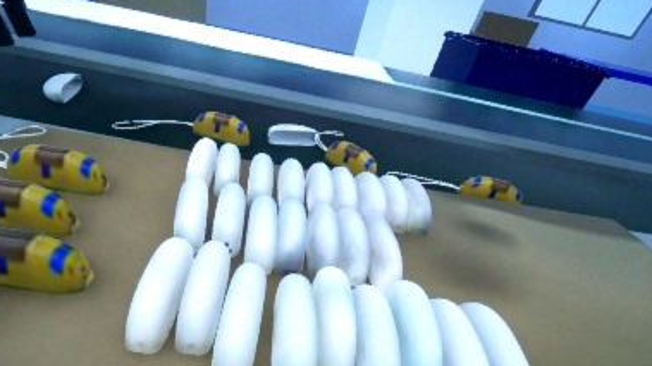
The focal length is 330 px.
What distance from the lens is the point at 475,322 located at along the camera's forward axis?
0.273 meters

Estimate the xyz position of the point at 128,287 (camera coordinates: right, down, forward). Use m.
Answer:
(-0.158, 0.083, 0.239)

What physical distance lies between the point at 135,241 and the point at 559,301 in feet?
1.411

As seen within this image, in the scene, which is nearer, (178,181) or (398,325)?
(398,325)

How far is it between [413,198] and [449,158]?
0.339 m

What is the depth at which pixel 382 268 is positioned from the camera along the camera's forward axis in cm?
30.8

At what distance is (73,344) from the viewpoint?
0.191 m

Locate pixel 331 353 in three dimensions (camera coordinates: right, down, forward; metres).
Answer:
(0.001, 0.115, 0.217)

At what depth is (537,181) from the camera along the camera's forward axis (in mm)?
730

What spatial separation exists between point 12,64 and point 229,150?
57.6 cm

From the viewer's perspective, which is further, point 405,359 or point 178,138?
point 178,138

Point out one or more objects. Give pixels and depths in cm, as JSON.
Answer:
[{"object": "yellow toy", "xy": [40, 258], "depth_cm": 20.3}]

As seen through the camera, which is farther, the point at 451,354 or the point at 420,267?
the point at 420,267

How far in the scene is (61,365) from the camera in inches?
7.06

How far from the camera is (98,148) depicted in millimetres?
392

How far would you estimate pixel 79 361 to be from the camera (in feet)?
0.604

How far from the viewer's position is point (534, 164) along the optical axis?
820 millimetres

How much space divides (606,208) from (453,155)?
0.913ft
